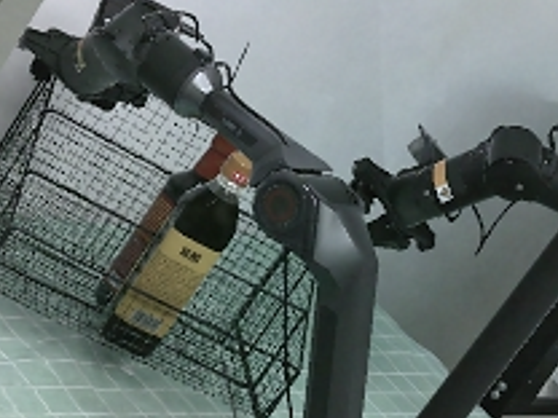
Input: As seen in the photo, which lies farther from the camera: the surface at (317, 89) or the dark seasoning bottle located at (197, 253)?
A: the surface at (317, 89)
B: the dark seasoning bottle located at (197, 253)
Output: A
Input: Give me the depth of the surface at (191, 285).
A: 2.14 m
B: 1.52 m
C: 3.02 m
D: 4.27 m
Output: A
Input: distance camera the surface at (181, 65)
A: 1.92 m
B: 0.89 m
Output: A
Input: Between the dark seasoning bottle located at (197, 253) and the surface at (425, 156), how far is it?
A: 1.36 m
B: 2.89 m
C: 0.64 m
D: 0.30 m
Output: D
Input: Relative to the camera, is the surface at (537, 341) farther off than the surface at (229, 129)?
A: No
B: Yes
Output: B
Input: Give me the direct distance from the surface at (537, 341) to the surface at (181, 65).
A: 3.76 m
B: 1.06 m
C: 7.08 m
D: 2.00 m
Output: B
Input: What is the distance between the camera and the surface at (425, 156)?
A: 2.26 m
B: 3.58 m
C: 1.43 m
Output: A
